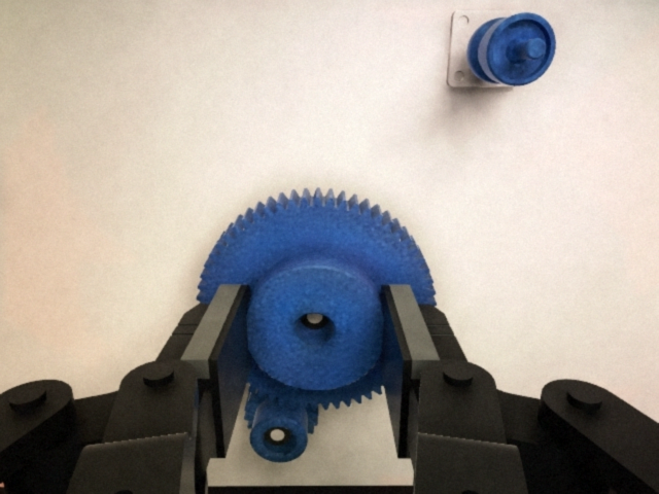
Would you say point (397,144) lies more than 30 centimeters from where the camera is? No.
What's the z-distance of point (6,304) from the camera? Measure in centimeters. A rough figure will do. 15 centimeters.
point (492,67) or point (499,341) nearer to camera Point (492,67).
